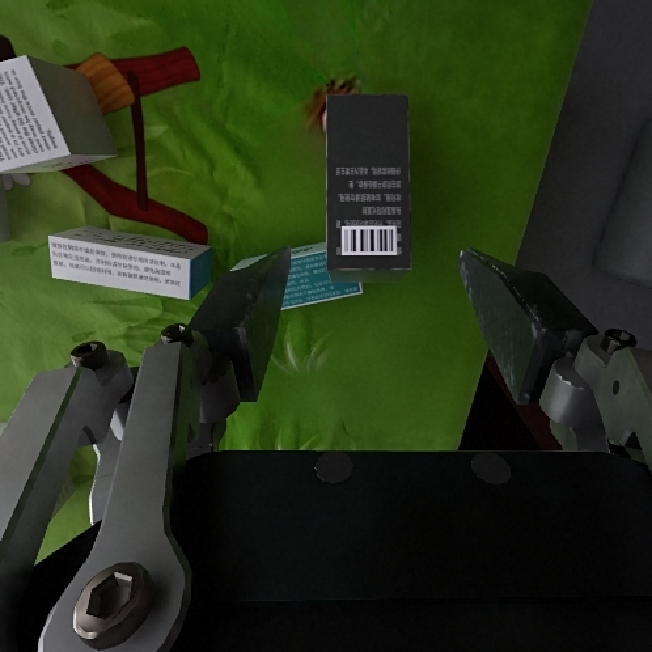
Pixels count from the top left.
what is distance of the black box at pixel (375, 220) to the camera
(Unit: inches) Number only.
6.4
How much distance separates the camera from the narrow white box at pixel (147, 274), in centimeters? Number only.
21.0
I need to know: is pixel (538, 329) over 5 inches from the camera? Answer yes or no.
No
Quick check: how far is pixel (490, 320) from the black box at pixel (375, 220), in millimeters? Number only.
80
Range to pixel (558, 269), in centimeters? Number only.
50.5
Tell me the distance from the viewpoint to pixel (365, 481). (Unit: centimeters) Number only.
4.5
